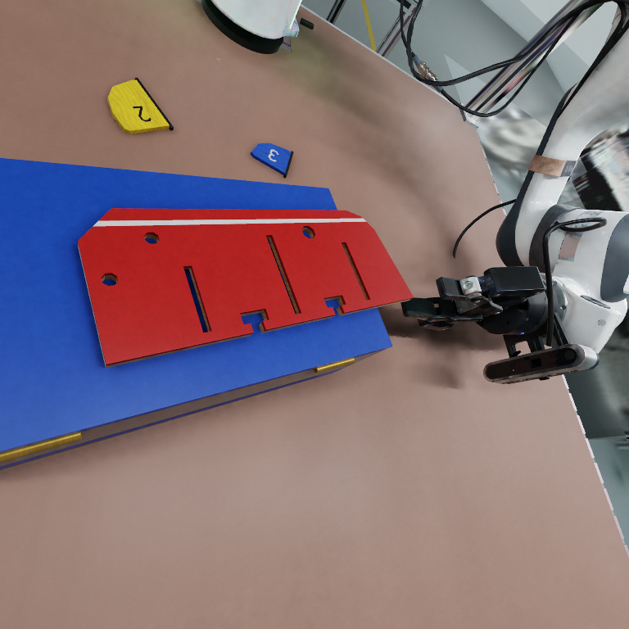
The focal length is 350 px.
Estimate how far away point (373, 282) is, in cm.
32.8
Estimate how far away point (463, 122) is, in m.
0.916
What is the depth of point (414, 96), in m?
0.826
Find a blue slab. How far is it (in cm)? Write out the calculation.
Location: (261, 153)
Opposite edges: (258, 144), (289, 165)
Size in pixels = sqrt((289 - 258)^2 + (165 - 144)^2) = 37 px
Physical size ≈ 5.1 cm
Depth = focal length * physical size / size in pixels = 350 * 5.1 / 37 = 48.2 cm
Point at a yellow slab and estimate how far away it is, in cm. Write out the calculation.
Location: (149, 117)
Opposite edges: (116, 85), (149, 130)
Size in pixels = sqrt((149 - 116)^2 + (130 - 85)^2) = 56 px
Physical size ≈ 6.6 cm
Depth = focal length * physical size / size in pixels = 350 * 6.6 / 56 = 41.2 cm
